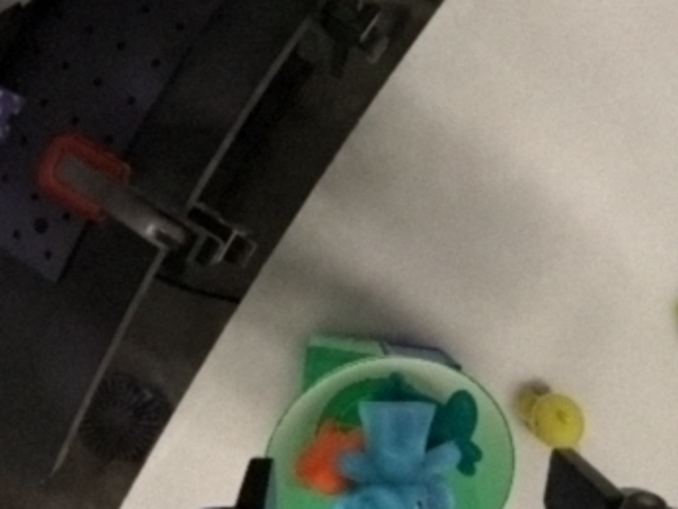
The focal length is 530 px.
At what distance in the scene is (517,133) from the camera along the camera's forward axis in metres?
0.419

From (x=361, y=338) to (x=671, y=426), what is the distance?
0.335 m

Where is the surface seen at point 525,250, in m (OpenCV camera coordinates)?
(0.154, -0.006, 0.424)

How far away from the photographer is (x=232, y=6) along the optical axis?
0.963ft

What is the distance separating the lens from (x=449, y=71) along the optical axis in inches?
16.27

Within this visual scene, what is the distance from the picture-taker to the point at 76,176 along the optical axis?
0.830 feet

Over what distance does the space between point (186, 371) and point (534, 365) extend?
77.1 centimetres

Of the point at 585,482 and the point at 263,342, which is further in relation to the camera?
the point at 263,342

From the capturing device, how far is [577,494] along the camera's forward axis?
0.127 m

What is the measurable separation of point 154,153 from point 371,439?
20.7cm

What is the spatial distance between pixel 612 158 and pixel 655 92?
0.088 metres

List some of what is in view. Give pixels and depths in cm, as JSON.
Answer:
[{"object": "yellow rubber toy animal", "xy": [556, 420], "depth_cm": 35.5}]

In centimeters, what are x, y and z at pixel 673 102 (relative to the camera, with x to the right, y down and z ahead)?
(31.6, -15.6, 42.8)

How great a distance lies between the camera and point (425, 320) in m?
0.421

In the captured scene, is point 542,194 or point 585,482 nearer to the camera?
point 585,482

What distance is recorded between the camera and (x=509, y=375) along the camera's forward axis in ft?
1.406

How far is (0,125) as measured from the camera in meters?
0.264

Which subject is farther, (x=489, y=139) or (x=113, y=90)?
(x=489, y=139)
